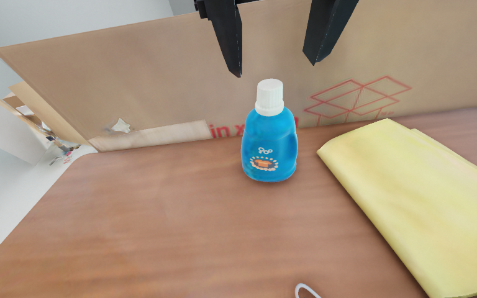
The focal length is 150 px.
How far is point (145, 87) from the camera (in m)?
0.208
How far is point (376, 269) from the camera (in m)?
0.130
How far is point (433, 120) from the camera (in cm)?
23.4
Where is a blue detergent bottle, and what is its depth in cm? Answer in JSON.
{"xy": [258, 141], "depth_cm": 14.4}
